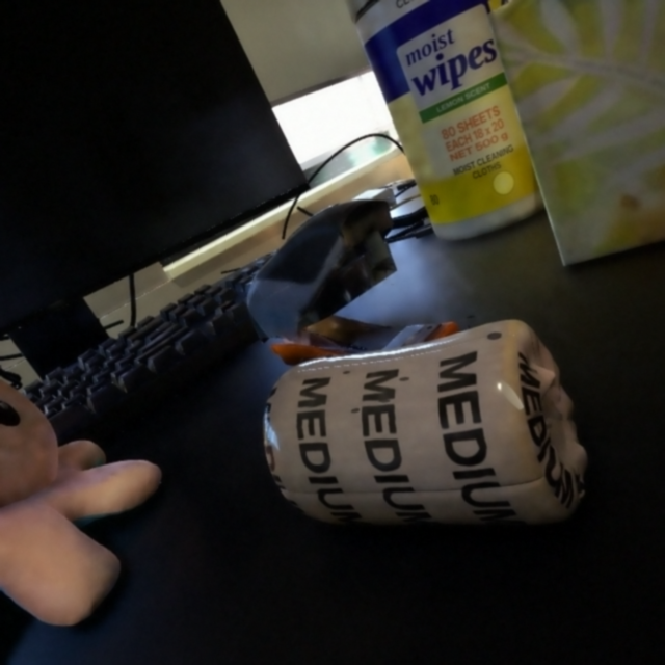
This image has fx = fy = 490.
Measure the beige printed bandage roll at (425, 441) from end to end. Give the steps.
True span ≈ 8.5 cm
Edge pixels: (271, 472), (573, 412)
Span in the image = √((573 - 271)² + (472 - 412)²) = 308 px
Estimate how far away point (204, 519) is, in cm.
19.8
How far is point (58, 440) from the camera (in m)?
0.319
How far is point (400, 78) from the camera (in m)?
0.360
